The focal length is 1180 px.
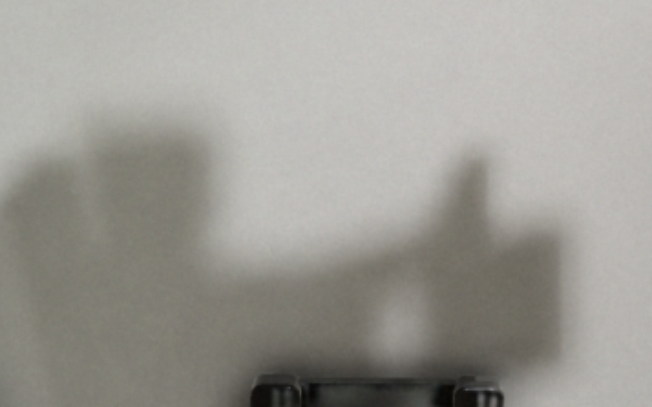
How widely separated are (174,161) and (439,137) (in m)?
0.063

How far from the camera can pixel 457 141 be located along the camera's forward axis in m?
0.277

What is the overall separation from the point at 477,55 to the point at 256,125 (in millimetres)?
54

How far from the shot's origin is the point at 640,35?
27.1 centimetres

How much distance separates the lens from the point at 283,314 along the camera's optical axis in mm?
287

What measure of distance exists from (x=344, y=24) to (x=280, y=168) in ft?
0.122

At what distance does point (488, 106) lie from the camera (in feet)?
0.903

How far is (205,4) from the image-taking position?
274 millimetres

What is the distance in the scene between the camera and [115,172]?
0.925 ft

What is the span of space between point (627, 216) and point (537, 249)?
0.023 meters

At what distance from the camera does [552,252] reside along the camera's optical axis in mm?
281

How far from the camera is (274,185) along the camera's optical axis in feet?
0.922

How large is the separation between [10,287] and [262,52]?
84mm

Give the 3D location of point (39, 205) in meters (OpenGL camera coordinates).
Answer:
(-0.068, 0.000, -0.284)

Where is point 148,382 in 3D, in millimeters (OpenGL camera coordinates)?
(-43, -44, -292)

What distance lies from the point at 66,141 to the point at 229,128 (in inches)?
1.51

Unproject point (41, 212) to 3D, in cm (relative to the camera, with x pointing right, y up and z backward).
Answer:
(-6.8, -0.2, -28.5)

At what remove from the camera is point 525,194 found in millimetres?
279
